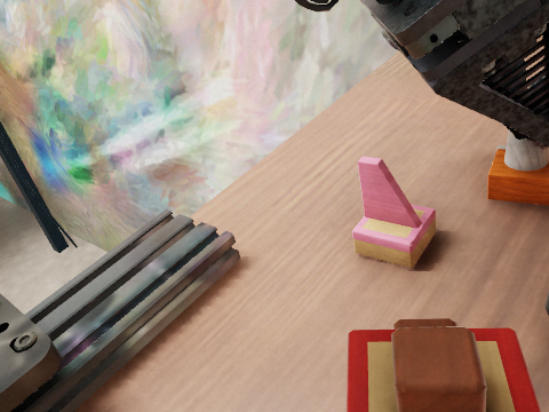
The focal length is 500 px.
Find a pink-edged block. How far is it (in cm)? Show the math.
Pixel: (383, 228)
Edges: (363, 209), (435, 215)
Span in pixels = sqrt((435 - 363)**2 + (215 - 209)**2) = 72 px
True span ~ 3.5 cm
Depth = focal length * true span / span in pixels = 500 * 3.5 / 72 = 24.3 cm
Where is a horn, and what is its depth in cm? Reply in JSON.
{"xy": [534, 179], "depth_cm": 25.5}
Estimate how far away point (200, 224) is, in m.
0.292
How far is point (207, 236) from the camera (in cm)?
28.2
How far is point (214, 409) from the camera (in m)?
0.210
